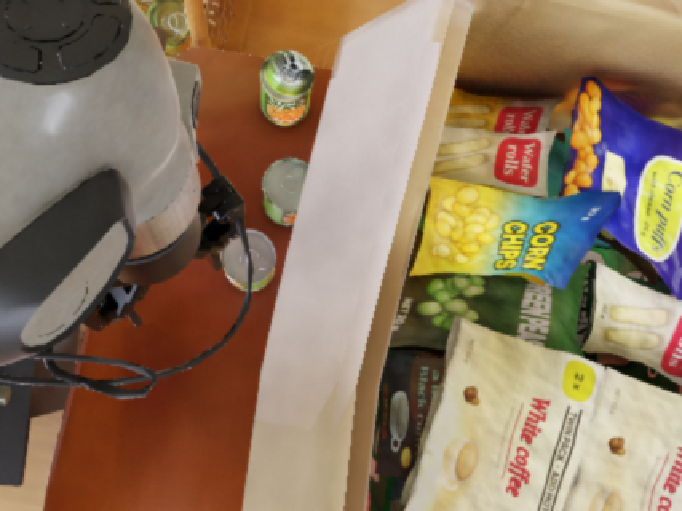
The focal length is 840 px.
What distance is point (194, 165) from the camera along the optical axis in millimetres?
479

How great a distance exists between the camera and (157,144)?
40.3 cm

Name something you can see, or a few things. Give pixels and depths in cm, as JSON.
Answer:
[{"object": "purple-blue snack bag", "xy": [633, 149], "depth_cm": 62.9}, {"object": "white snack packet", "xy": [670, 347], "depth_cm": 65.9}]

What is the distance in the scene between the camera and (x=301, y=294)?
1.932 feet

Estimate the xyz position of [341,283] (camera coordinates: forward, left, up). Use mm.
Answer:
(548, 0, -18)

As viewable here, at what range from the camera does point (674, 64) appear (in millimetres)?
602

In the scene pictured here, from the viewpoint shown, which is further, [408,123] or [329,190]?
[329,190]

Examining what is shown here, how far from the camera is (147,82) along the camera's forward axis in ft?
1.214

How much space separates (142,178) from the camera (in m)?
0.413

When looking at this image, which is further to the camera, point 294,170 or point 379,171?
point 294,170

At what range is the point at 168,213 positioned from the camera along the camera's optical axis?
0.464 metres

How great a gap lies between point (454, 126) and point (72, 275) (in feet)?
1.474

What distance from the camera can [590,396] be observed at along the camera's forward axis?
25.41 inches

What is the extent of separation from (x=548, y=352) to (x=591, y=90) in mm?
206

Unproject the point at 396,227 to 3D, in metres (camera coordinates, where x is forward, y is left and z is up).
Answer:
(0.528, -0.035, 0.018)

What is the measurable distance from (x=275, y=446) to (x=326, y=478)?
69mm

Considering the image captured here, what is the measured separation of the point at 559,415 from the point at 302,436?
0.214 metres

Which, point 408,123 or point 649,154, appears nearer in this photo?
point 408,123
